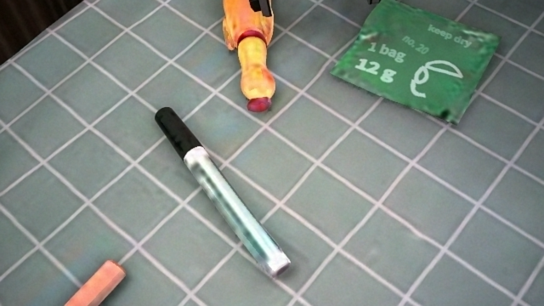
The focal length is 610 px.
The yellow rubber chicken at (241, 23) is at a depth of 43.1 cm.
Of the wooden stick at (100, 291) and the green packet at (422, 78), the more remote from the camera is the green packet.
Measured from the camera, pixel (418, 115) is 41.3 cm away.
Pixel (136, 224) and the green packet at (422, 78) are 21.6 cm apart.
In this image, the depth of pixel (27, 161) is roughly 40.8 cm.
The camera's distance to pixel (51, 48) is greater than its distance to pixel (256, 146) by 6.1 cm.
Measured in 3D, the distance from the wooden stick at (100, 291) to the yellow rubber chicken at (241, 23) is 20.7 cm.
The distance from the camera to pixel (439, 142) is 39.9 cm.
